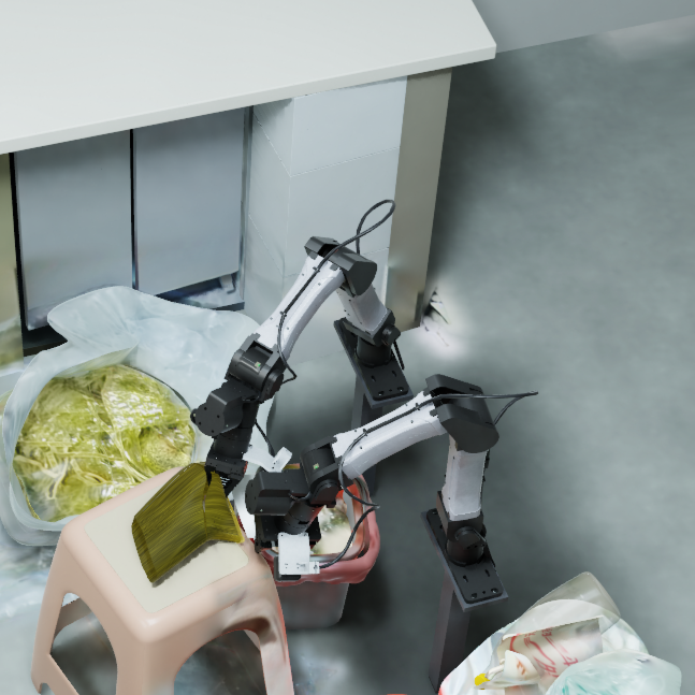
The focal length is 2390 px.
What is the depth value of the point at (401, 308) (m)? 4.89 metres
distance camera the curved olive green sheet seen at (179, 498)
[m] 3.96 metres
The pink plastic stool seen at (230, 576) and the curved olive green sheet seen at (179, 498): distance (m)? 0.15 metres
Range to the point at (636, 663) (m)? 4.03 metres
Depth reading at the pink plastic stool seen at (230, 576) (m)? 3.95 metres
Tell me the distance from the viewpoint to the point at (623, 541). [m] 4.64 metres
